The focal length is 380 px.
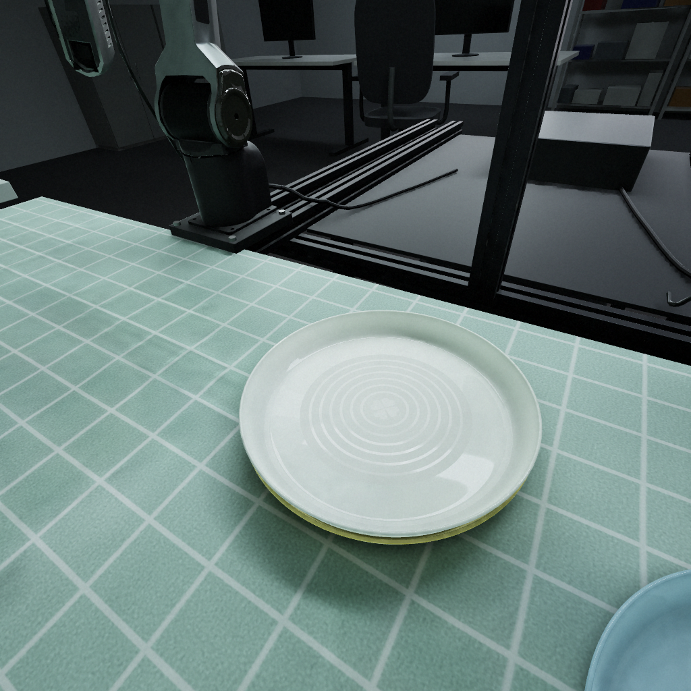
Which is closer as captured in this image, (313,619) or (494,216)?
(313,619)

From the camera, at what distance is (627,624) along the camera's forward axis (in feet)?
0.525

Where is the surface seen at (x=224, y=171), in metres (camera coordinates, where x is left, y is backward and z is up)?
(0.143, -0.450, 0.205)

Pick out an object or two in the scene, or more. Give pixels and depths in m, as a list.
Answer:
- black cable (297, 195): 0.570 m
- white plate (455, 412): 0.249 m

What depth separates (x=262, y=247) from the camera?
52.2cm

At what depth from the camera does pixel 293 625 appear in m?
0.175

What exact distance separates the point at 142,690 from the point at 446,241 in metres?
0.512

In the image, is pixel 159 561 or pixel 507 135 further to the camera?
pixel 507 135

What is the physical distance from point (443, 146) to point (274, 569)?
0.969m

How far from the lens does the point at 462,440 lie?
232 mm

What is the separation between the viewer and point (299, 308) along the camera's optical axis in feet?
1.219

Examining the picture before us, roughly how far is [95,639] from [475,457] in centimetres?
20.7

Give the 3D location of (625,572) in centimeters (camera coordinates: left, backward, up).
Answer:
(-13.6, -18.5, -11.0)

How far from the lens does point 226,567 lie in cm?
19.5

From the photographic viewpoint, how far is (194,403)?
0.281 metres

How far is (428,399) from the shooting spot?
25.9cm

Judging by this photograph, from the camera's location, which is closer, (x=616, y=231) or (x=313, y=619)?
(x=313, y=619)

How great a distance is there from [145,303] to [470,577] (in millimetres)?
368
